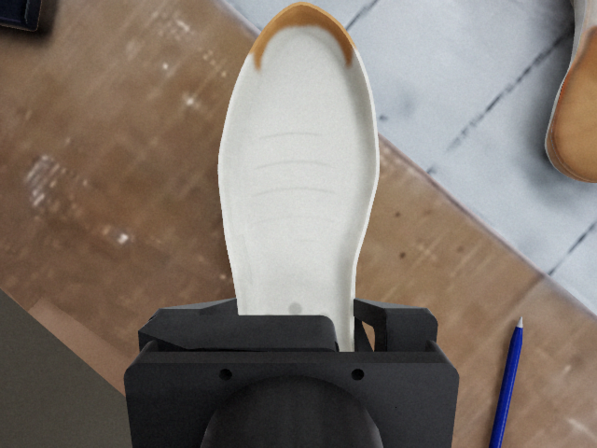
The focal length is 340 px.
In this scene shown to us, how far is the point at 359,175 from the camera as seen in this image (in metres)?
0.207

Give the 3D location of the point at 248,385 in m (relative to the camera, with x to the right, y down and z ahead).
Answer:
(-0.015, 0.049, 0.103)

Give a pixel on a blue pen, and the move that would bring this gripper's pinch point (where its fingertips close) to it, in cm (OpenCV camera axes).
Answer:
(508, 389), offset (16.3, 7.5, 5.2)

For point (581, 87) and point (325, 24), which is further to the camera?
point (581, 87)

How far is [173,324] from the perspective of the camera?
12.5cm

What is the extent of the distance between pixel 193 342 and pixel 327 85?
0.521 feet

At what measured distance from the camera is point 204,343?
0.118 meters

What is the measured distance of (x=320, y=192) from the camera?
208 millimetres

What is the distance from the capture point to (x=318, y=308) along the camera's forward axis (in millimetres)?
198

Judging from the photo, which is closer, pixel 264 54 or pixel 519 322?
pixel 264 54

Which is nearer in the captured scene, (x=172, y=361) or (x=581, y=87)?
(x=172, y=361)

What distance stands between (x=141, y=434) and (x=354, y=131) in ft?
0.586

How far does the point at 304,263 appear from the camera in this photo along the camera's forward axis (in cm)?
20.2

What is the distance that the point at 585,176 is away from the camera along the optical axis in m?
0.264

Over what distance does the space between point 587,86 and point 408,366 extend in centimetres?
28.3

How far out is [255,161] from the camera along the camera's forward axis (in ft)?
0.686

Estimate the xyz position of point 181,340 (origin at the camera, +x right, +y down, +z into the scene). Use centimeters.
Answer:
(-4.1, 4.0, 11.9)
